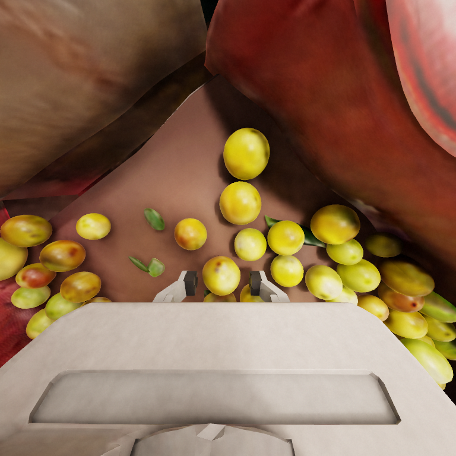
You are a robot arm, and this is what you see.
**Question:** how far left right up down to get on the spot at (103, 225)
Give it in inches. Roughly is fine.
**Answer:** left 5; up 2

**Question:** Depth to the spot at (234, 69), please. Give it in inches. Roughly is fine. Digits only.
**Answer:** 4

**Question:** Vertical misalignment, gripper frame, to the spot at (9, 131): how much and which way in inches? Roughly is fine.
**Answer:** up 5

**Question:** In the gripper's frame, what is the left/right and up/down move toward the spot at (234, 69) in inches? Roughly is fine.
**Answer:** right 0; up 7

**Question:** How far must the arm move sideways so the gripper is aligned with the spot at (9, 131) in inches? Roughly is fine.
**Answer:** left 6

